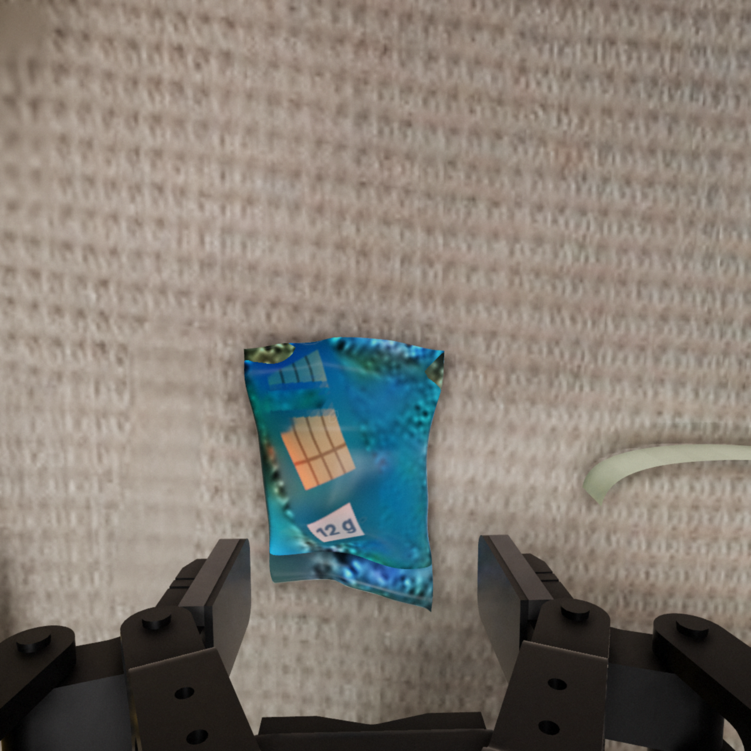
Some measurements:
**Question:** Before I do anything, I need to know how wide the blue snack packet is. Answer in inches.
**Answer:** 2.1 inches

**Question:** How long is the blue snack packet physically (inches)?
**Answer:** 3.2 inches

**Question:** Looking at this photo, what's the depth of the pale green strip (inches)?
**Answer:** 7.9 inches

